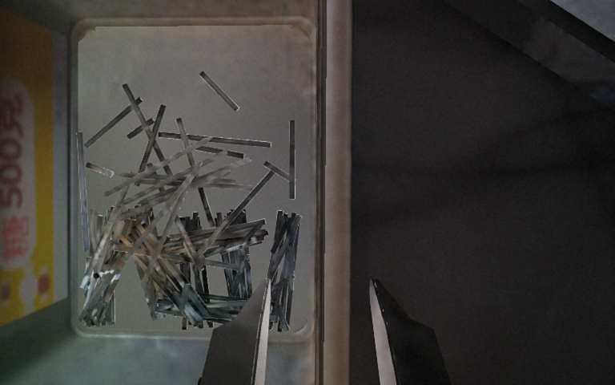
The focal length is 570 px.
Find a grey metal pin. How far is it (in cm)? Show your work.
Location: (172, 178)
Edge pixels: (117, 206), (227, 151)
Size in pixels = sqrt((227 - 117)^2 + (206 - 151)^2) = 123 px
Actual size ≈ 6.2 cm
Distance = focal length * actual size / size in pixels = 570 * 6.2 / 123 = 28.7 cm
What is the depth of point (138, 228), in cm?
28.5
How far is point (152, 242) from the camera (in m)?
0.284
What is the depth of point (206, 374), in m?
0.125
